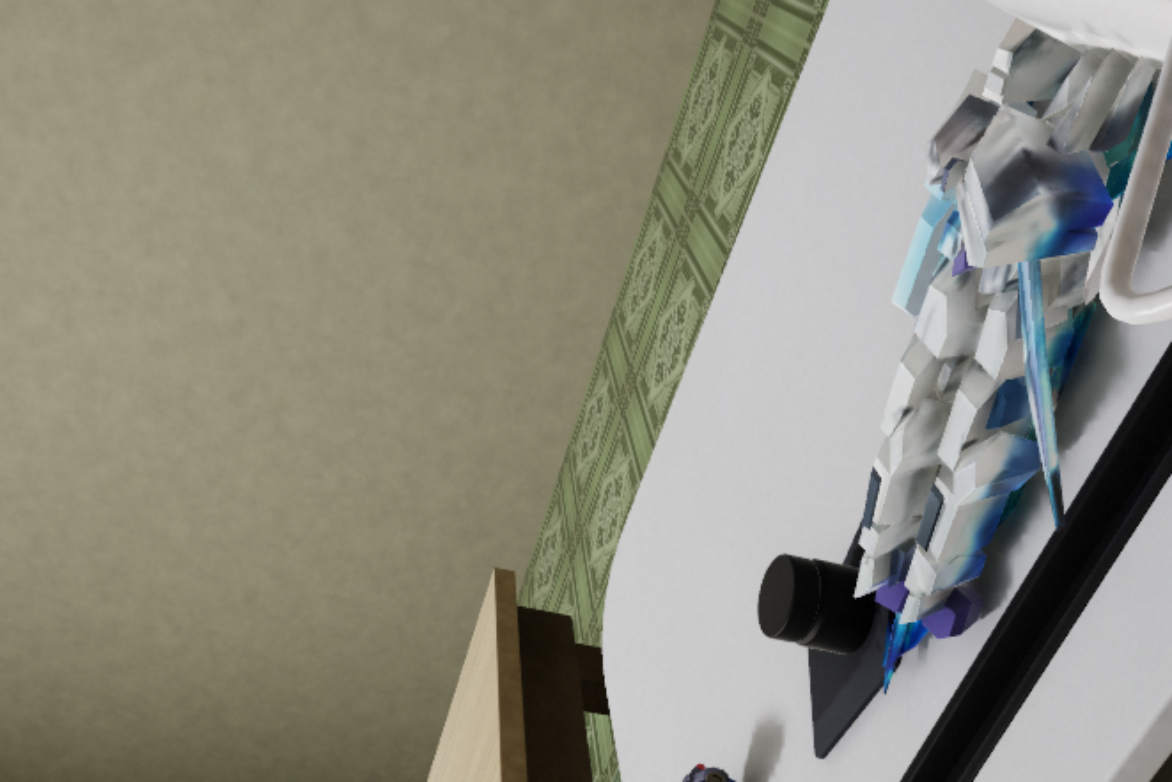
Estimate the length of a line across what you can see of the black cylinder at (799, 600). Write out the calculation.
Real span ≈ 4.0 cm
Opposite edges: (759, 592), (873, 615)
Span in the image = √((873 − 759)² + (615 − 592)²) = 116 px
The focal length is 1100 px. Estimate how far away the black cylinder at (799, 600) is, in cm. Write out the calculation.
Depth = focal length × real span ÷ span in the image = 1100 × 4.0 ÷ 116 = 37.9 cm
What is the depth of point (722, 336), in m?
0.58
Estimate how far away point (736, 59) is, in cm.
173.3
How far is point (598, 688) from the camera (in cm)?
97.7
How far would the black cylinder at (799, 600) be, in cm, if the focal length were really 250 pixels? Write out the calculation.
Depth = focal length × real span ÷ span in the image = 250 × 4.0 ÷ 116 = 8.6 cm
